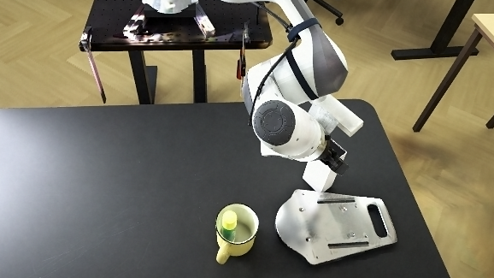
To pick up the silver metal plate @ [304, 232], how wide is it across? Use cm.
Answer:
16.4
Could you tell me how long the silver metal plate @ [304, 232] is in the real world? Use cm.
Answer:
28.9
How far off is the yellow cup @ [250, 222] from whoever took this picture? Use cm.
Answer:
84.8
